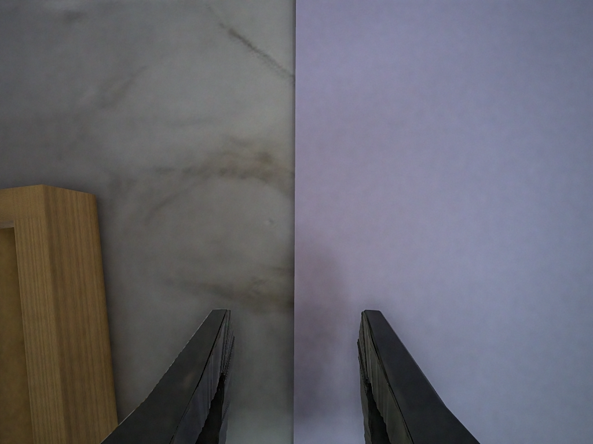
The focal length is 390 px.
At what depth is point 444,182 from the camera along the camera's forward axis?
0.389ft

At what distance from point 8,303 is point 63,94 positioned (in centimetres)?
6.5

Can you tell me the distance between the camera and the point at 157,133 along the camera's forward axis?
122mm

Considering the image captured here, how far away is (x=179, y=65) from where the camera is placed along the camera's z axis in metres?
0.122

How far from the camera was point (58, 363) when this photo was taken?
0.095 metres

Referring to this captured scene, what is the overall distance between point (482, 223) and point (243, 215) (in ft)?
0.240

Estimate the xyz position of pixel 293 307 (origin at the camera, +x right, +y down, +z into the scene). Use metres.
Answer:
(-0.001, 0.026, 0.120)

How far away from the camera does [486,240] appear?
11.8cm

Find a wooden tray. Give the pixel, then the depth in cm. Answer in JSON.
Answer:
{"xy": [78, 330], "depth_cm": 10.4}

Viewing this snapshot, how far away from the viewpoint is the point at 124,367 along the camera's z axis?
0.392 ft

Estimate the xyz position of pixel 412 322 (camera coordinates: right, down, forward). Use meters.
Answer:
(0.035, 0.030, 0.117)

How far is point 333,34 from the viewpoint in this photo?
4.72 inches

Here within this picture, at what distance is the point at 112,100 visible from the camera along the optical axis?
122 mm

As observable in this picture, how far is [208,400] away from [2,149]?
105 mm

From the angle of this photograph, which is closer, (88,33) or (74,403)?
(74,403)

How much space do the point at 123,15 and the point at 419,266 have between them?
0.122 meters
